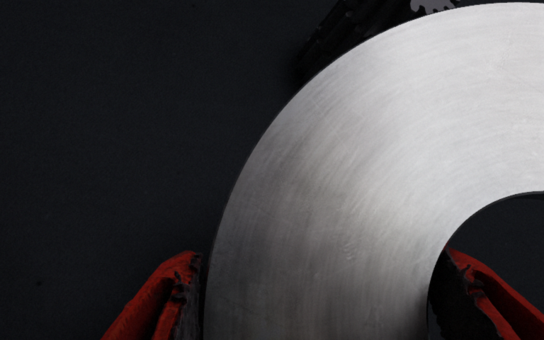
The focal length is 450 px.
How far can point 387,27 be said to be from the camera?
192 mm

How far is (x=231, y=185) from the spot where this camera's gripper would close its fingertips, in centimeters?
11.2

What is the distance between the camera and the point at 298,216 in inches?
3.53

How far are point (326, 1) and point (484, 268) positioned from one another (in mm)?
224

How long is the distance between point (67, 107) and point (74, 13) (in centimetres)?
4.8

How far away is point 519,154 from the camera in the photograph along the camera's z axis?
9.3 cm

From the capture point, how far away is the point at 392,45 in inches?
3.84

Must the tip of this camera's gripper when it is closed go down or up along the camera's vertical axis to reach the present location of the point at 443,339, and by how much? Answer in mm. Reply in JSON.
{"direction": "down", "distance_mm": 58}

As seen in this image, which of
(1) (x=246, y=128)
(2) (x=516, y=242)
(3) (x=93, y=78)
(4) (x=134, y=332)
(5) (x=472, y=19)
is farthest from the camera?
(2) (x=516, y=242)

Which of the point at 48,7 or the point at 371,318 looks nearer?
the point at 371,318

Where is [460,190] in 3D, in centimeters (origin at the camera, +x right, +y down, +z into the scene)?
(3.8, 0.4, 9.1)

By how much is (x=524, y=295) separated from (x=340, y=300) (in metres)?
0.215

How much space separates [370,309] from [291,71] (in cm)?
17.6

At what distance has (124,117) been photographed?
0.645ft

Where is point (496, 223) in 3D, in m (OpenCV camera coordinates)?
(0.131, 0.031, 0.263)

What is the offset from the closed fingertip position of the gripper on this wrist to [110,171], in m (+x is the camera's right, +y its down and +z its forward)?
(-0.076, -0.025, 0.088)

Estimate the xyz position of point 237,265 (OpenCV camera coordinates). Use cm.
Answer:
(-0.7, 1.9, 8.7)

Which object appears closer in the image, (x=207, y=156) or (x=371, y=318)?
(x=371, y=318)

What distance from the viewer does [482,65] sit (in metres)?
0.097

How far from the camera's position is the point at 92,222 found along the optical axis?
0.579 ft

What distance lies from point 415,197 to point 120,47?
0.544 feet

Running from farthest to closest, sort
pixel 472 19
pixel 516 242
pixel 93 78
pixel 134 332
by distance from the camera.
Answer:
pixel 516 242
pixel 93 78
pixel 472 19
pixel 134 332

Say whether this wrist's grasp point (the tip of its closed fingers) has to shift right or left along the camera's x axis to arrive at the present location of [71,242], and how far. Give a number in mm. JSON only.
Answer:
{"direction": "left", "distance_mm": 85}

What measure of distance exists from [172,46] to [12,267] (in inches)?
4.73

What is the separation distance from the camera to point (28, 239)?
0.166 m

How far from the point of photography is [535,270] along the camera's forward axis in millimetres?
263

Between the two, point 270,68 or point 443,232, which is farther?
point 270,68
